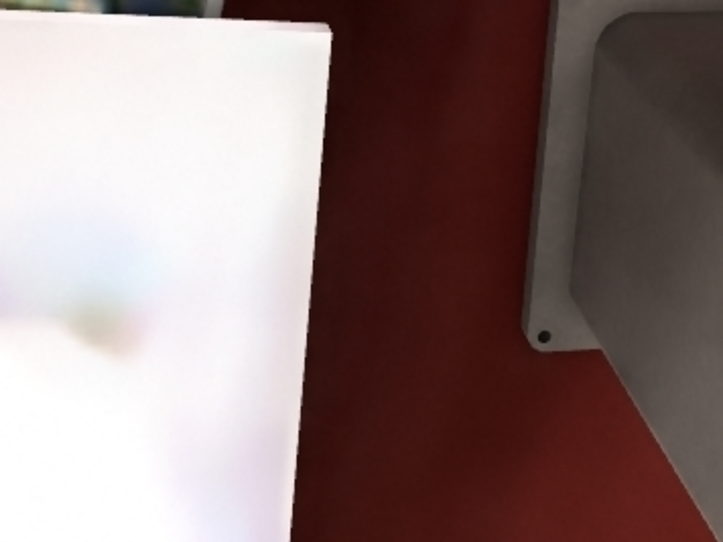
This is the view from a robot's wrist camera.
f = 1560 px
**what's the real distance the point at (x=577, y=297) to the point at (x=614, y=502)
A: 9 cm
B: 20 cm
C: 14 cm**
C

**Distance of the point at (x=43, y=175) from the lens?
A: 50 cm
B: 33 cm
C: 77 cm
D: 21 cm**
D

**How far from the camera would you say the point at (x=577, y=297) is?
A: 45 cm
B: 68 cm**
B

**I want the one farther from the camera, the point at (x=721, y=500) or the point at (x=614, y=502).
A: the point at (x=614, y=502)
B: the point at (x=721, y=500)**
A

**camera to the point at (x=541, y=295) distance pls
A: 42 cm
B: 69 cm
C: 115 cm**
B

**Does the camera see the point at (x=222, y=195) at a greater distance than the point at (x=594, y=220)?
A: Yes
B: No**
B

**What distance separates the point at (x=222, y=195) from the point at (x=541, y=295)?
A: 49 cm
B: 85 cm**
A

**How far is the point at (x=43, y=175) from the point at (x=721, y=500)?
A: 37 cm
B: 20 cm**
A

